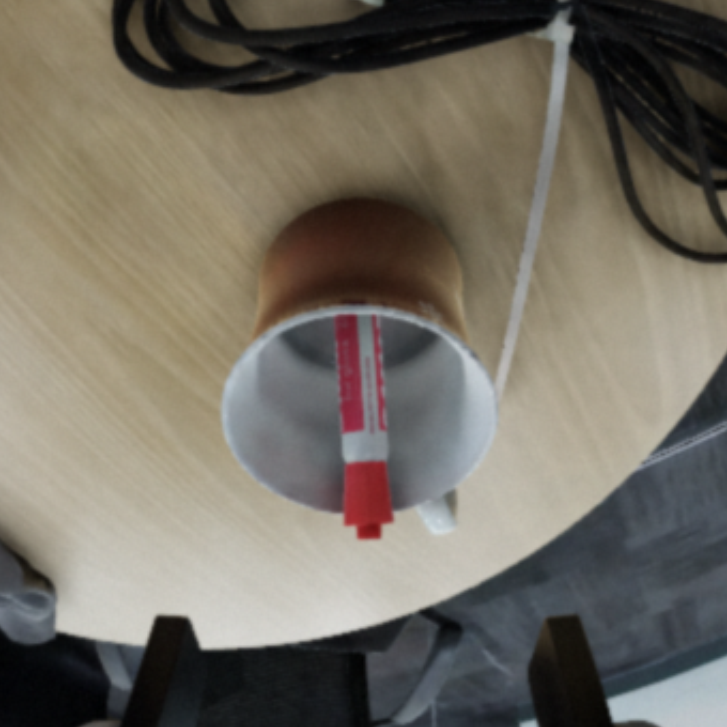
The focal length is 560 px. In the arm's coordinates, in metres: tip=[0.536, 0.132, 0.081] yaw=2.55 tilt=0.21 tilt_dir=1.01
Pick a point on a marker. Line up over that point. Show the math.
Marker: pixel (351, 362)
Where the gripper would land: (365, 329)
Gap right in the picture ≈ -0.004 m
Gap up in the picture ≈ -0.008 m
Picture right, in the arm's axes = (cos(yaw), sin(yaw)) = (cos(2.55), sin(2.55)) = (-0.830, 0.558)
Picture up, in the arm's axes = (-sin(yaw), cos(yaw)) = (-0.558, -0.830)
Move = gap right · picture right + gap up · picture up = -0.004 · (-0.830, 0.558) + (-0.008) · (-0.558, -0.830) = (0.008, 0.004) m
New position = tip + move = (0.536, 0.132) + (0.008, 0.004) = (0.544, 0.136) m
Distance to move = √(0.008² + 0.004²) = 0.009 m
Lined up before moving (within 0.02 m)? 0.009 < 0.02, so yes
